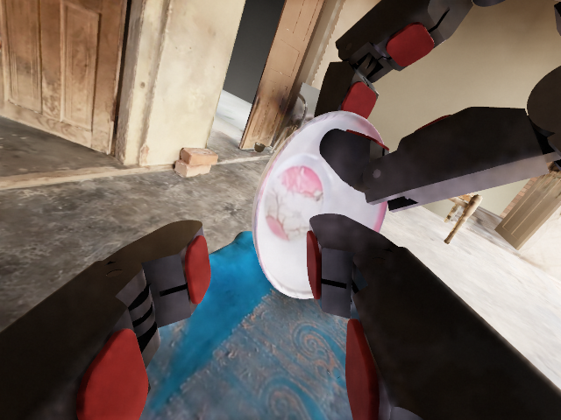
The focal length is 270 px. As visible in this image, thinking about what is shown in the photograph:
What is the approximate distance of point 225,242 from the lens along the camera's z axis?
1.307 meters

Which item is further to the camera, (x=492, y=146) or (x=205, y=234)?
(x=205, y=234)

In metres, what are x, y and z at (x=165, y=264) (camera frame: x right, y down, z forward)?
(-0.055, 0.026, 0.129)

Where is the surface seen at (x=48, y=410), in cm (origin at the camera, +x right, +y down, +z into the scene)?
(-5.3, 4.6, 6.2)

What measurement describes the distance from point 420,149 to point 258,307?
31.5 centimetres

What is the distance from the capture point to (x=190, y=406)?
259 millimetres

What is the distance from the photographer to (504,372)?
0.207 feet

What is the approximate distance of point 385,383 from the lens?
0.065 meters

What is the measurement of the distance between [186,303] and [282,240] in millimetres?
131

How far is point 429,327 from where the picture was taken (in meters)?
0.077

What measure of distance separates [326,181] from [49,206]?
124.8cm

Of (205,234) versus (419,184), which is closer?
(419,184)

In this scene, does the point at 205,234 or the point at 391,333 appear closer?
the point at 391,333

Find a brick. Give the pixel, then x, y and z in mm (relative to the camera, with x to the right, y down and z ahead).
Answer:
[201,153], at (-523, -373, 1782)

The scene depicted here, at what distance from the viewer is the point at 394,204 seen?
20.2 cm

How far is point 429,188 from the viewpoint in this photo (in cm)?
16.2

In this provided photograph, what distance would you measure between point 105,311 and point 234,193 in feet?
5.703

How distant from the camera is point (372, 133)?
234 mm
